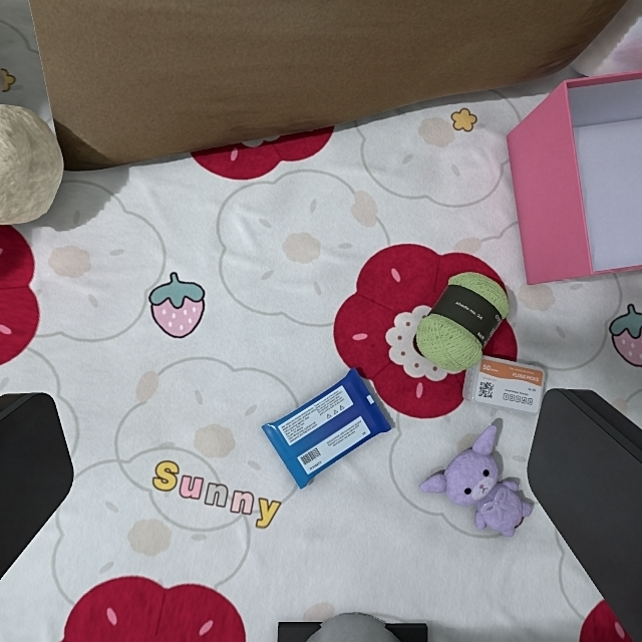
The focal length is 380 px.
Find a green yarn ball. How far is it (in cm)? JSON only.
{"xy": [454, 334], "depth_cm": 41.2}
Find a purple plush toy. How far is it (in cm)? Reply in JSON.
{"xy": [504, 511], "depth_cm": 43.3}
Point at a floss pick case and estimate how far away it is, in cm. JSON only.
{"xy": [518, 394], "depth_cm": 44.5}
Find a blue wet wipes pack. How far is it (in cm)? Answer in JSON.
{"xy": [314, 428], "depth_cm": 44.1}
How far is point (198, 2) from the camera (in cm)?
33.5
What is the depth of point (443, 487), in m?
0.437
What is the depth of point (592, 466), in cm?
5.5
